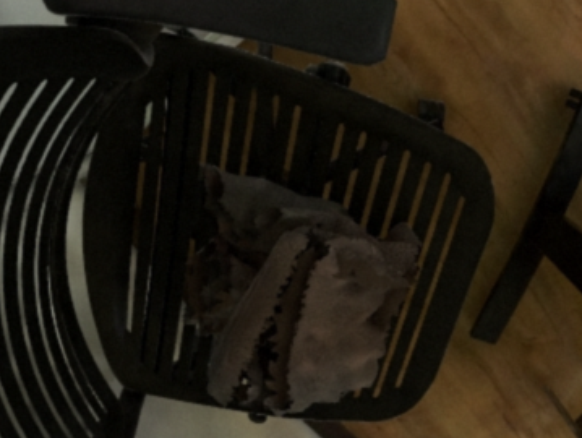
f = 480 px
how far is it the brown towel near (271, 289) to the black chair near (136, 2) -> ~246 millimeters
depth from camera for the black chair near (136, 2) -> ~266 millimeters
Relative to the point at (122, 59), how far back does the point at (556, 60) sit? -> ~560 millimeters
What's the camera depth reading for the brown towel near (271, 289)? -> ~396 millimeters
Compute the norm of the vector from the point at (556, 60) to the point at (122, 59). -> ~917 millimeters
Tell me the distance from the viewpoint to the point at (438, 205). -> ~1003 millimeters
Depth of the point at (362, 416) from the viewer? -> ~595 millimeters
